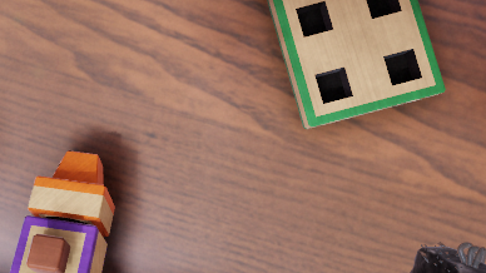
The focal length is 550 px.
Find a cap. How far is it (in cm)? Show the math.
Position in the image: (62, 195)
Endpoints: (36, 176), (111, 198)
Size in pixels = sqrt((111 - 36)^2 + (198 - 176)^2) = 78 px
Physical size ≈ 3.4 cm
Depth = focal length * physical size / size in pixels = 550 * 3.4 / 78 = 24.0 cm
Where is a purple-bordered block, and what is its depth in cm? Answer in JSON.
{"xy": [41, 257], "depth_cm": 21.4}
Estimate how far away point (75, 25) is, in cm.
27.8
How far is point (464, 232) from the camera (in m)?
0.259
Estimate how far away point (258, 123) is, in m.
0.269
